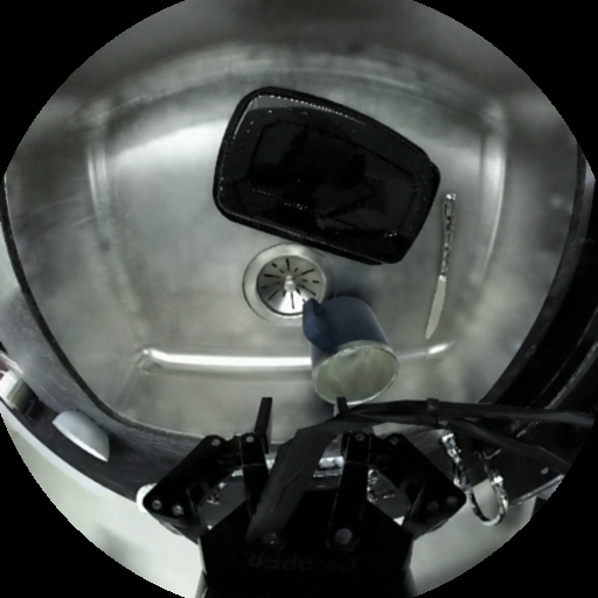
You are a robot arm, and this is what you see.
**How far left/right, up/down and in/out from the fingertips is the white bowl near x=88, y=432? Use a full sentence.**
For the tool tip to get to the white bowl, move it 32.4 cm left, 13.0 cm down and 0.6 cm forward.

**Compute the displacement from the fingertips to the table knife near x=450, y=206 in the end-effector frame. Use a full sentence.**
Using the gripper's own axes, the move from the fingertips to the table knife is 17.3 cm right, 17.1 cm up and 8.9 cm forward.

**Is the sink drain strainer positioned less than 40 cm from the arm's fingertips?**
yes

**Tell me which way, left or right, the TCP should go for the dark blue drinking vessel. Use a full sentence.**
With respect to the fingers, the dark blue drinking vessel is located on the right.

